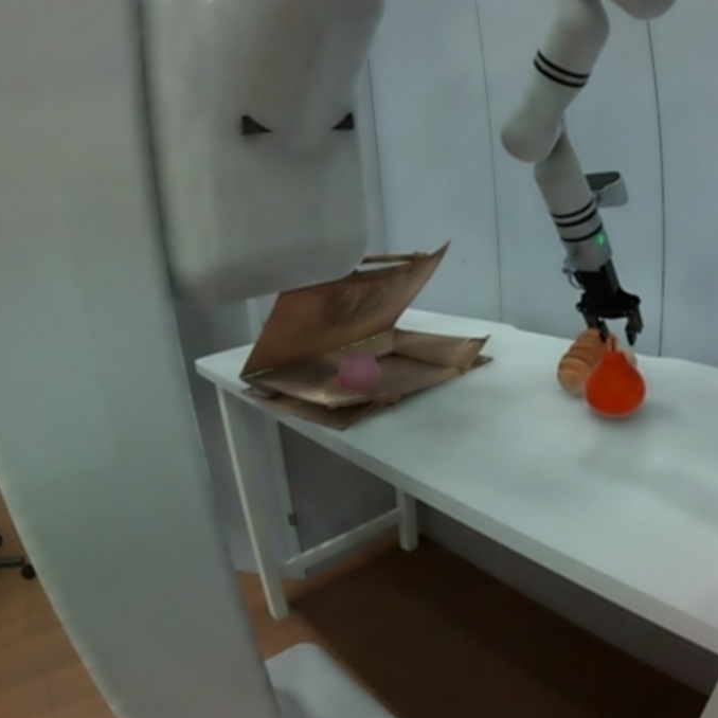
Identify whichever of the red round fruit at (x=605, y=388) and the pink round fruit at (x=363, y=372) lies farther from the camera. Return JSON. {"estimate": "pink round fruit"}
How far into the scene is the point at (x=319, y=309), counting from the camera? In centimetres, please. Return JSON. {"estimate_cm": 82.5}
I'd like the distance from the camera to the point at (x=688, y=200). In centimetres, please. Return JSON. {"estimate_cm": 76.9}
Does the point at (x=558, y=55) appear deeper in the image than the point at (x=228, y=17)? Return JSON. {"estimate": true}
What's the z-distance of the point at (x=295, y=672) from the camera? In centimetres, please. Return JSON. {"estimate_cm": 80.8}
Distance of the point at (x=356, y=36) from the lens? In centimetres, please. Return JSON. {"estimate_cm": 31.7}
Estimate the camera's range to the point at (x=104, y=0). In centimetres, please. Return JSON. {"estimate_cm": 27.8}
